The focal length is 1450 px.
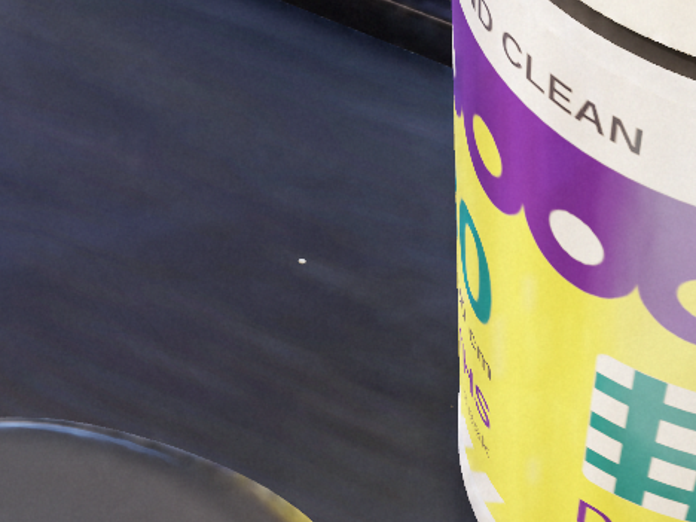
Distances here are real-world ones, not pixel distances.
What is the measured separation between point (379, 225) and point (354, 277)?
0.057 feet

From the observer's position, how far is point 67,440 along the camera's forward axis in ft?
0.510

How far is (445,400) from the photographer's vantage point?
1.141 ft

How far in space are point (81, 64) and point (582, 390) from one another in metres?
0.234

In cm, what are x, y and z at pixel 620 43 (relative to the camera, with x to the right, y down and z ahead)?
(3.1, -2.5, 16.8)

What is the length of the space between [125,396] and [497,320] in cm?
13.8

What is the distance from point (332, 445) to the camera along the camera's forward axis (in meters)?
0.343

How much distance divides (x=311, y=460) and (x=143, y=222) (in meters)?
0.086

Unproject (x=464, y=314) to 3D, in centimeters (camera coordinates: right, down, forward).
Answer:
(2.2, 1.0, 27.0)

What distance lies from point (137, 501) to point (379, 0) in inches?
10.66

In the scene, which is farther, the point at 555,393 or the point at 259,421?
the point at 259,421

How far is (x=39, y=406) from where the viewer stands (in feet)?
1.167

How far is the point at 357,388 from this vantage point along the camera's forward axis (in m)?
0.352

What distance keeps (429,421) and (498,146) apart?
14.8 cm

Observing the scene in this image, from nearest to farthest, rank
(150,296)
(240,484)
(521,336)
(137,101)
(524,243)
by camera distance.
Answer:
(240,484) → (524,243) → (521,336) → (150,296) → (137,101)

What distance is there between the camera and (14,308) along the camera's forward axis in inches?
14.68

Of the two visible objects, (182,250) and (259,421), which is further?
(182,250)

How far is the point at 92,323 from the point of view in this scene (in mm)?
368

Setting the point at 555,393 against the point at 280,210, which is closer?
the point at 555,393

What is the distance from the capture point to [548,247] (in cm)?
21.1

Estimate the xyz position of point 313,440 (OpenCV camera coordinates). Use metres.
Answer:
(-0.008, 0.043, 0.344)

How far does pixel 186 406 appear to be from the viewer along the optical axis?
352 mm

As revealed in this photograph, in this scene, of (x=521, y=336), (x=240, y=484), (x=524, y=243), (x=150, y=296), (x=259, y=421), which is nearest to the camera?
(x=240, y=484)
